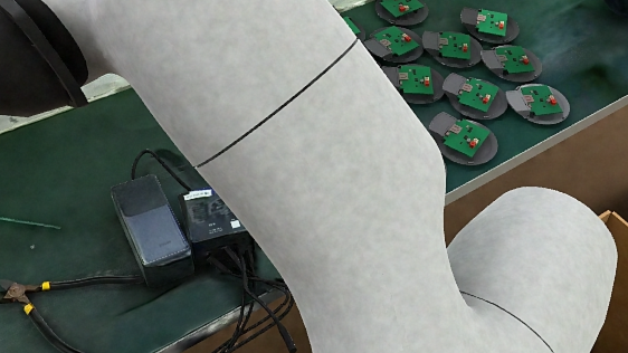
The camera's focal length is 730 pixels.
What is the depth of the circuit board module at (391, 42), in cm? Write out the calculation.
Real size ≈ 8.9 cm
Endpoints: (368, 37), (423, 51)
Size in the image = √((423 - 368)² + (51 - 37)²) = 57 px
Distance = focal length · real size / size in the image = 730 · 8.9 / 57 = 114.0 cm
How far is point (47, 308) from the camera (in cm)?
79.8
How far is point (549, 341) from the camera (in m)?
0.400
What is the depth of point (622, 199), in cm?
199.9
